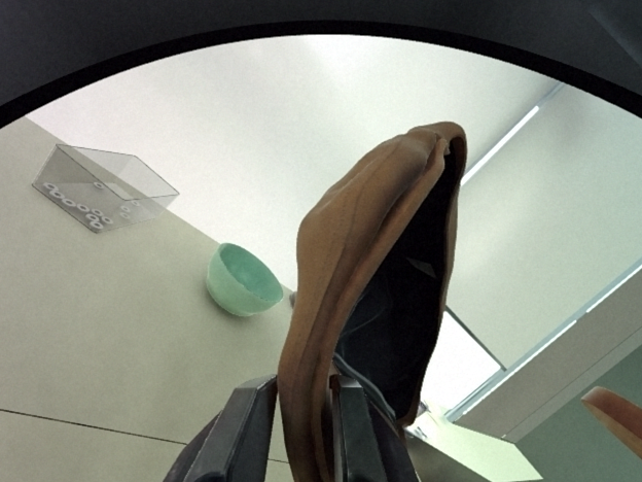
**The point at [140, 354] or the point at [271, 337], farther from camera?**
the point at [271, 337]

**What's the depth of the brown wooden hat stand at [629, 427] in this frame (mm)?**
~123 mm

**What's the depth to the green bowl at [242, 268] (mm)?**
~474 mm

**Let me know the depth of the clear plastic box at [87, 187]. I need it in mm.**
~302 mm

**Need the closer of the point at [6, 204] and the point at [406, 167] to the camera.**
the point at [406, 167]

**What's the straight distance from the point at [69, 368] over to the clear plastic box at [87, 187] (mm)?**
~204 mm

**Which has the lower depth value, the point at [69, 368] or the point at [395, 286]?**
the point at [69, 368]

